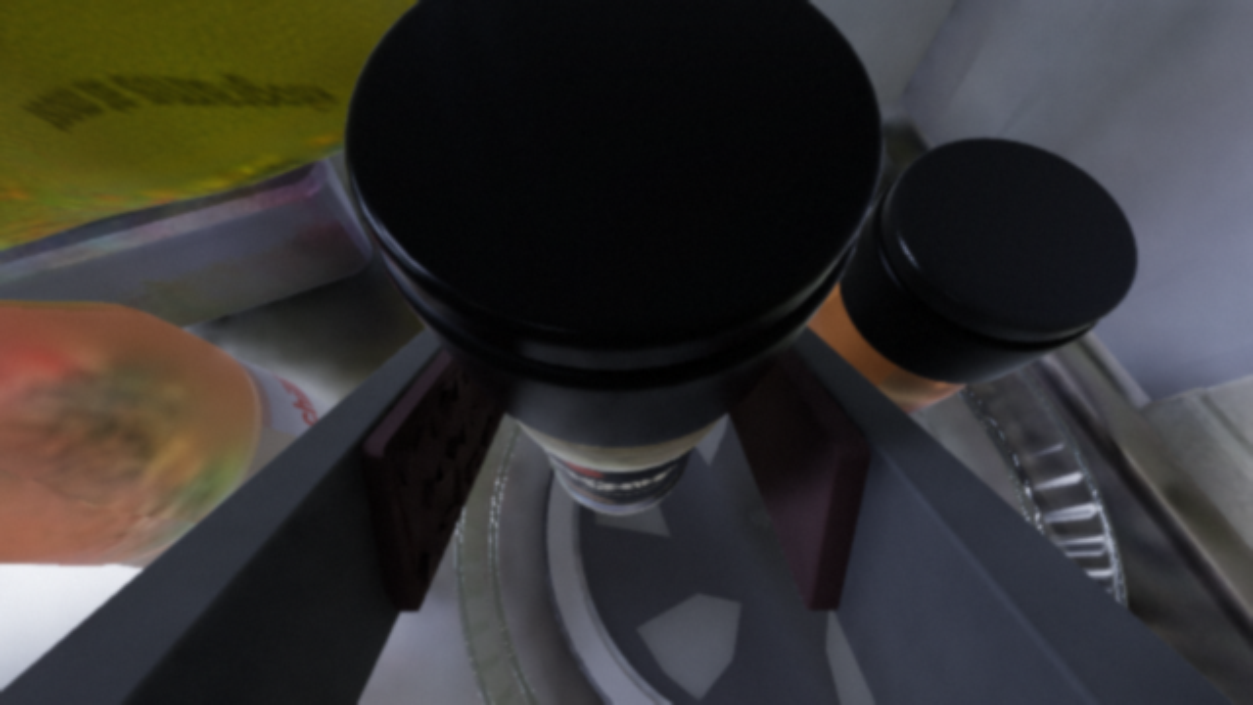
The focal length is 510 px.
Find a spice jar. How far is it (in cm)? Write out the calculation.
Location: (553, 190)
Opposite edges: (348, 185), (879, 185)
Size in pixels = 879 − 348 = 531 px
True size ≈ 3.5 cm
Distance = focal length × true size / size in pixels = 510 × 3.5 / 531 = 3.4 cm
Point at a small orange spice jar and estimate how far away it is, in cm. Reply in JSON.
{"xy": [1067, 239], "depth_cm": 8.4}
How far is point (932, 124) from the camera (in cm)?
20.4
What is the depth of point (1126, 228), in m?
0.085
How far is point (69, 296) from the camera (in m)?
0.178
